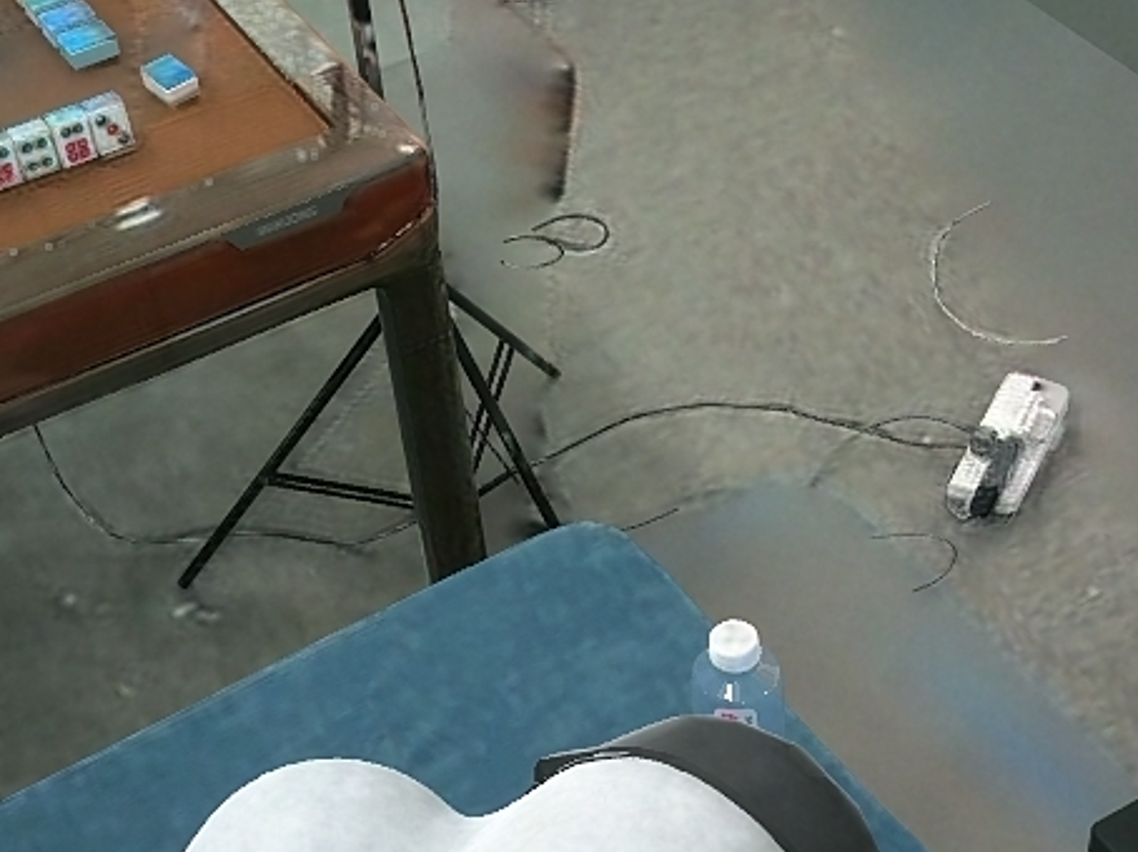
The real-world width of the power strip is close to 9 centimetres.
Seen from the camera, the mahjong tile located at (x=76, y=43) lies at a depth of 209 centimetres.
